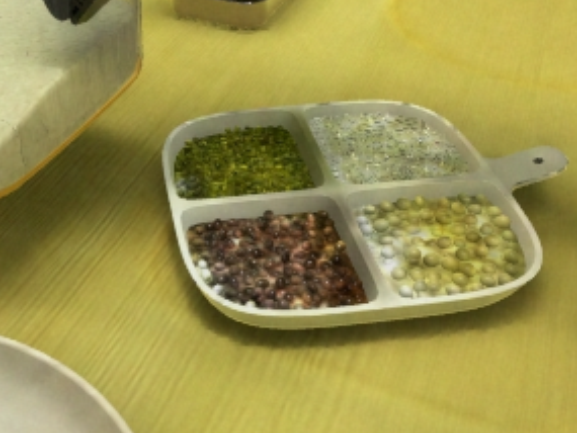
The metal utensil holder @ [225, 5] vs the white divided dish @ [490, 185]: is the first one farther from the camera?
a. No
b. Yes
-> b
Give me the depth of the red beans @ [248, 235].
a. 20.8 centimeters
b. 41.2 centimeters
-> b
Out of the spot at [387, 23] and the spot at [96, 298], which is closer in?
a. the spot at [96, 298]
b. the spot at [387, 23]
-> a
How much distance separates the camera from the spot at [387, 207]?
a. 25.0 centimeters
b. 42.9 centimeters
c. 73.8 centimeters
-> b
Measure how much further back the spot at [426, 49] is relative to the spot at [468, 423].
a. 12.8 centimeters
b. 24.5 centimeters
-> b
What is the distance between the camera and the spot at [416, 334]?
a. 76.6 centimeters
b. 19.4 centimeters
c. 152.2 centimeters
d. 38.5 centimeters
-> d
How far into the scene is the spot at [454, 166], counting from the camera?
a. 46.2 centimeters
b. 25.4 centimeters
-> a
